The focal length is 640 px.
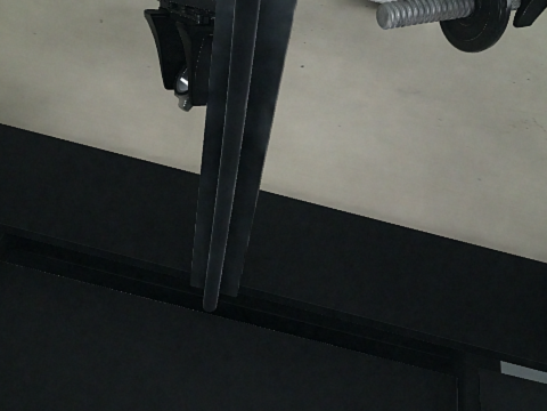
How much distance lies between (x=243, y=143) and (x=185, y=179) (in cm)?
18.8

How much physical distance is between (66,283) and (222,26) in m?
0.269

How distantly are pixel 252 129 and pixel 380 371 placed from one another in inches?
9.00

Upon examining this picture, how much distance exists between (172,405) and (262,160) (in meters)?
0.190

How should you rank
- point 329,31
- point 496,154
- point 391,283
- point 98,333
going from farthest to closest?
point 329,31, point 496,154, point 391,283, point 98,333

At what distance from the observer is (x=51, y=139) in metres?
0.560

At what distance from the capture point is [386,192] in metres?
0.624

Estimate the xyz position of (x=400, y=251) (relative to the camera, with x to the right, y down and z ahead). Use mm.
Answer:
(105, 38, 539)

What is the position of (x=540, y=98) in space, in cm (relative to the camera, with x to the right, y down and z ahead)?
(30.6, -12.2, 75.5)

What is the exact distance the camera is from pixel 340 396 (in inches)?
18.60

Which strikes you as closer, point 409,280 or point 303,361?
point 303,361

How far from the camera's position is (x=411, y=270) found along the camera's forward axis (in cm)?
52.9

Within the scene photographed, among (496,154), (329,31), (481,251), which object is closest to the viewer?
(481,251)

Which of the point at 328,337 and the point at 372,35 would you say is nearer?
the point at 328,337

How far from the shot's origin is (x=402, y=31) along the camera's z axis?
803 mm

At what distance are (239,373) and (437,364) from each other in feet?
0.571

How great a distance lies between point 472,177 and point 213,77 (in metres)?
0.389

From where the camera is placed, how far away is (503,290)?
1.738 ft

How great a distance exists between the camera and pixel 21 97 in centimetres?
63.2

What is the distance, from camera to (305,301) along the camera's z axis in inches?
19.46

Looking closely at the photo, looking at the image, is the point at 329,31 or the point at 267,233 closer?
the point at 267,233

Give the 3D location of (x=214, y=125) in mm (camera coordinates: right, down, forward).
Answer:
(-34, -46, 370)

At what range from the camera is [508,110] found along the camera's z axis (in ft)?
2.404
